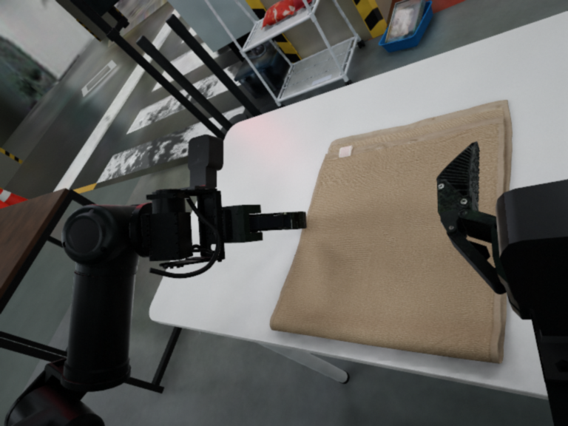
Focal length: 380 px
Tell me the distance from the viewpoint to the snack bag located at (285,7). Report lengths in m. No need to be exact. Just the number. 2.2
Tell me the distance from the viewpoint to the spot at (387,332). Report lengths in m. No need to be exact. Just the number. 0.5
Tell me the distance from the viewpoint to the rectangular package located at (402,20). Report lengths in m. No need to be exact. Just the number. 2.2
